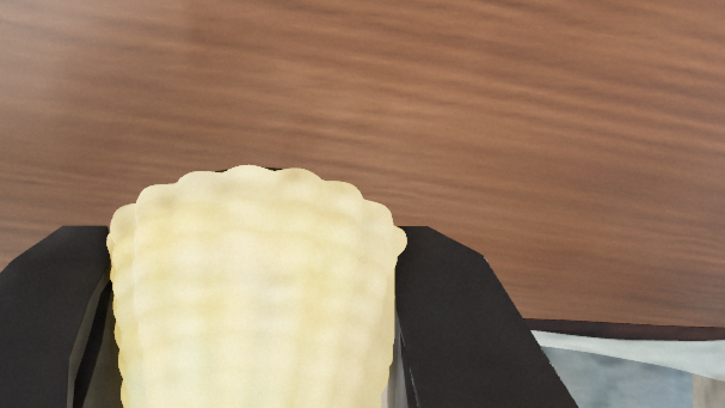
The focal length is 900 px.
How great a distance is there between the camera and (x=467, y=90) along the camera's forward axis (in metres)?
0.147

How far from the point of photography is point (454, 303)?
0.102 meters

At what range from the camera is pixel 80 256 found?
4.31 inches

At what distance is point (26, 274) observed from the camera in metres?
0.106

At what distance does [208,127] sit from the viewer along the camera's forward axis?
0.153 m

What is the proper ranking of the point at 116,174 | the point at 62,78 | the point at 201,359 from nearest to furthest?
the point at 201,359
the point at 62,78
the point at 116,174

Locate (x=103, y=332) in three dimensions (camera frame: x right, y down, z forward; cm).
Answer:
(-2.9, 1.4, 10.1)

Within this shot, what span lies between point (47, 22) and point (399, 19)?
0.052m

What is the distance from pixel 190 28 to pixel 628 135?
77 mm

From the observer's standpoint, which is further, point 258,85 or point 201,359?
point 258,85

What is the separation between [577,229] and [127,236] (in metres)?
0.105

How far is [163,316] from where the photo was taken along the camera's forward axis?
9.5 cm

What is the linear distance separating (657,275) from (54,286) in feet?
0.456

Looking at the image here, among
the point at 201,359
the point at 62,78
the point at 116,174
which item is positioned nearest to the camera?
the point at 201,359

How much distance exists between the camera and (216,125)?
0.499ft

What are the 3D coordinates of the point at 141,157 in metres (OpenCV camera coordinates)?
(-0.039, -0.008, 0.159)

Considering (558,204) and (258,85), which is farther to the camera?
(558,204)

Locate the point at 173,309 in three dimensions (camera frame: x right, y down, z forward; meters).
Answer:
(-0.020, 0.011, 0.095)

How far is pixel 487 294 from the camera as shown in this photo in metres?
0.104

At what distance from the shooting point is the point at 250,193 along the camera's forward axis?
9.9 centimetres

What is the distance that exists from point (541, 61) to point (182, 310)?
0.245 feet

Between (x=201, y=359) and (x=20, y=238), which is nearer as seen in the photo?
(x=201, y=359)
